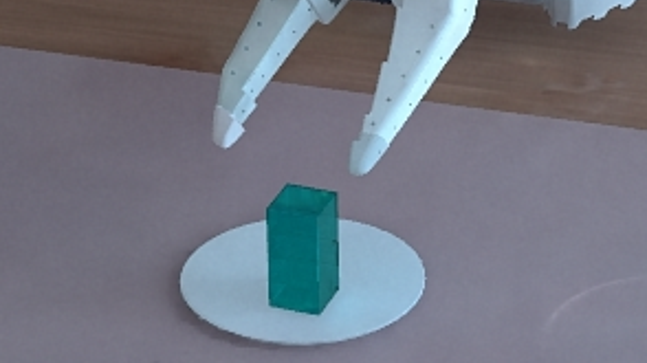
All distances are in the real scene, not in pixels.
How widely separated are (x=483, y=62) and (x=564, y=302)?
0.650 feet

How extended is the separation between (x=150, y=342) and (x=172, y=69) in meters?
0.213

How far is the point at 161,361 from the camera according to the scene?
110.5cm

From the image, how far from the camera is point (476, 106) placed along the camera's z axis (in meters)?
1.273

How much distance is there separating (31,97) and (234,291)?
18.3 cm

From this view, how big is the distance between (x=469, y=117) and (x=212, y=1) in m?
0.157

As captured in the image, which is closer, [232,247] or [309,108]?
[232,247]

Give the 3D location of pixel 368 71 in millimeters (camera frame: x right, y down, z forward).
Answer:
(19, -46, 1302)

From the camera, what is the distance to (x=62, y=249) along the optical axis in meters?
1.175

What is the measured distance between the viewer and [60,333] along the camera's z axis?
1.123m

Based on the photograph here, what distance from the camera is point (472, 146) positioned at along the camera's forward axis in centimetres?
123.9

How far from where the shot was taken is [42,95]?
128.4 centimetres

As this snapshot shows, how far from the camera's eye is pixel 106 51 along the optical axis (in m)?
1.323

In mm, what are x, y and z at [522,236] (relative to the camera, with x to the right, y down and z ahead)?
(75, 21, 1176)

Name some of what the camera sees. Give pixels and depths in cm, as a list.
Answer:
- teal brick [311,214]: 110.4 cm
- white circle [379,265]: 115.4 cm

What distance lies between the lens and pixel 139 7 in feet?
4.460

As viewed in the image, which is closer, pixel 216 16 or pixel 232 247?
pixel 232 247
